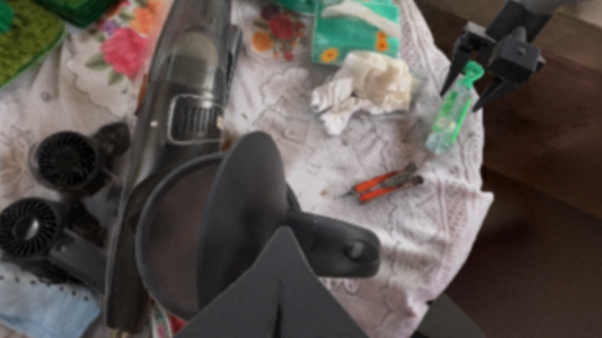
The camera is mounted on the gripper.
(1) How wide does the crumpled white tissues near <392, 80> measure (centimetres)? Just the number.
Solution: 6.8
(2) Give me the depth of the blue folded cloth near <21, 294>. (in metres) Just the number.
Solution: 0.386
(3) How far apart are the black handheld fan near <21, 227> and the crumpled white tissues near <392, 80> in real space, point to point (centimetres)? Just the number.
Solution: 54.5
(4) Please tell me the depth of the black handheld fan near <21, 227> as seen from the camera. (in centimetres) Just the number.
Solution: 38.6
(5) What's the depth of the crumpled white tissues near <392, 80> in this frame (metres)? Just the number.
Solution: 0.451
